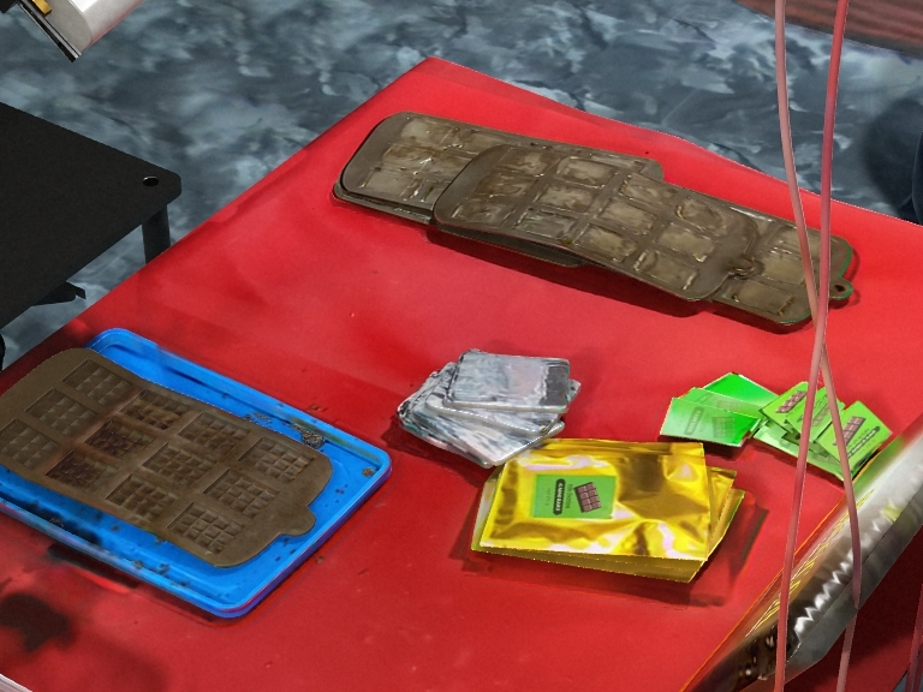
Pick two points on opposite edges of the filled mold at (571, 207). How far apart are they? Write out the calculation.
True size ≈ 21.8 cm
Edge pixels: (459, 172), (755, 265)
Size in the image = √((755 - 459)² + (265 - 172)²) = 310 px
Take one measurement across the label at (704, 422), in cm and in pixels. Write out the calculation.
True size ≈ 5.3 cm
Edge pixels: (666, 415), (750, 432)
Size in the image = √((750 - 666)² + (432 - 415)²) = 86 px
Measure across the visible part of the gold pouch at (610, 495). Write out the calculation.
True size ≈ 12.3 cm
Edge pixels: (497, 489), (709, 502)
Size in the image = √((709 - 497)² + (502 - 489)²) = 212 px
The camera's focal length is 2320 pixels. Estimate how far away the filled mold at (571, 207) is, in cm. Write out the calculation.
Depth = focal length × true size / size in the image = 2320 × 21.8 / 310 = 163.1 cm
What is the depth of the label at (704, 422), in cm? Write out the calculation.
Depth = focal length × true size / size in the image = 2320 × 5.3 / 86 = 143.0 cm
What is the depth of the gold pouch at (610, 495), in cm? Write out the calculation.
Depth = focal length × true size / size in the image = 2320 × 12.3 / 212 = 134.6 cm
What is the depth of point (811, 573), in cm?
113.6
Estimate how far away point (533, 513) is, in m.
1.327
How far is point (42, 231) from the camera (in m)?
1.630
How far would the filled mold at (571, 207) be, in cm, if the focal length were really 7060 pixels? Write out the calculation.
Depth = focal length × true size / size in the image = 7060 × 21.8 / 310 = 496.5 cm
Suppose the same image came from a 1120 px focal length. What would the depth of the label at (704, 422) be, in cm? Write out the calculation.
Depth = focal length × true size / size in the image = 1120 × 5.3 / 86 = 69.0 cm
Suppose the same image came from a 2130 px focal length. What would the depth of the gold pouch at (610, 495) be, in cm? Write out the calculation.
Depth = focal length × true size / size in the image = 2130 × 12.3 / 212 = 123.6 cm
